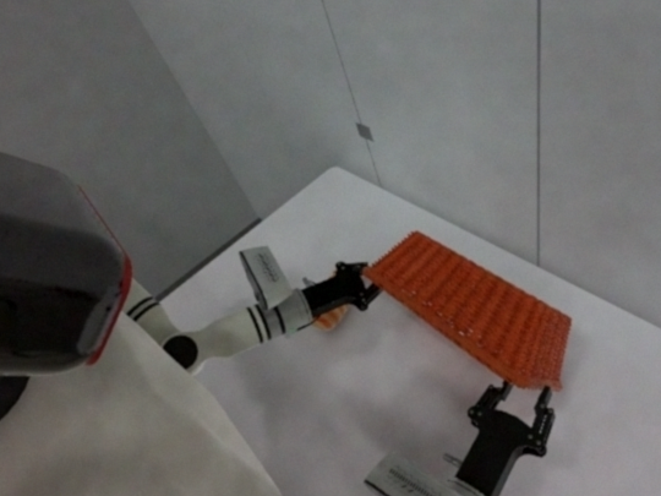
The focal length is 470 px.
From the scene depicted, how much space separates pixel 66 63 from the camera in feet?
5.306

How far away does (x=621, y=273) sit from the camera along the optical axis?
66.6 centimetres

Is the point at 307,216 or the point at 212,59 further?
the point at 212,59

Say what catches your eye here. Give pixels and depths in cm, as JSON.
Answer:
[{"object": "orange basket", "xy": [464, 299], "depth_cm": 60.1}]

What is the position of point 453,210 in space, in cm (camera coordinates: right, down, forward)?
(23.7, -7.3, 90.2)

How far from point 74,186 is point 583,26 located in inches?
19.40

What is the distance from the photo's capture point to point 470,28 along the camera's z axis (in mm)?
589

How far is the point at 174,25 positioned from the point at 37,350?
1.474 metres

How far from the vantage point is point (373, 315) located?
0.849 meters

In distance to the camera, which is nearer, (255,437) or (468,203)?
(255,437)

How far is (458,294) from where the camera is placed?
0.606 meters

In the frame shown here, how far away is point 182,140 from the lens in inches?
77.92

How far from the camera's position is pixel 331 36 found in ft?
2.743

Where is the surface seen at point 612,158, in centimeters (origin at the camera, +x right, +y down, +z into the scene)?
(33.3, -10.5, 55.3)

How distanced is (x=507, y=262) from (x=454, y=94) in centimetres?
31.8

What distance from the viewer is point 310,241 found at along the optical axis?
1.034m

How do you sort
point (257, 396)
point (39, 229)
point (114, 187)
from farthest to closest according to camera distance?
point (114, 187) > point (257, 396) > point (39, 229)

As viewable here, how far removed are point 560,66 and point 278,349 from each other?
626 millimetres
